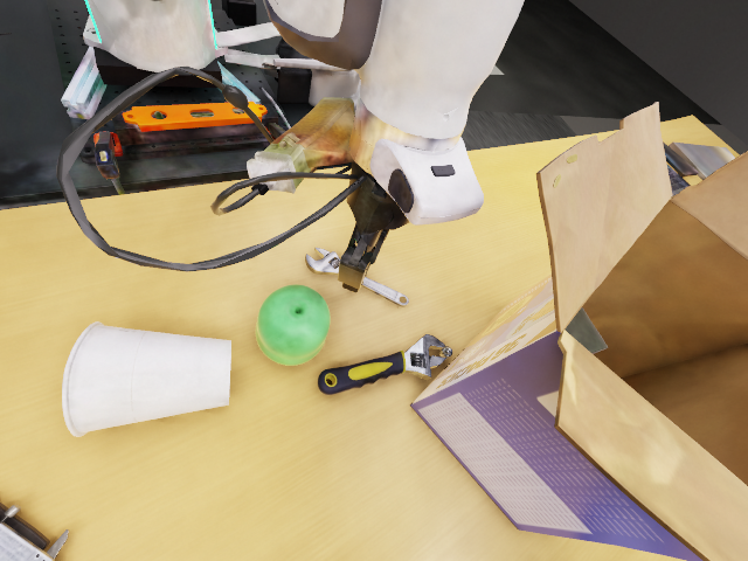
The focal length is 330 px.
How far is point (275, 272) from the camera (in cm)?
41.5
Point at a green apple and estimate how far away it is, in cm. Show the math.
Position in the image: (293, 325)
Endpoints: (279, 363), (305, 286)
Apparent size = √((305 - 279)² + (363 - 286)²) = 81 px
Physical size ≈ 8.5 cm
Distance = focal length · physical size / apparent size = 330 · 8.5 / 81 = 34.6 cm
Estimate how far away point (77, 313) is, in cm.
32.8
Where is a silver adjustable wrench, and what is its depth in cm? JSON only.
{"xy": [325, 268], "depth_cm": 42.8}
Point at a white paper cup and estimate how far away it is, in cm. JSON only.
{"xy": [124, 367], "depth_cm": 25.1}
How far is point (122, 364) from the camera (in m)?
0.25
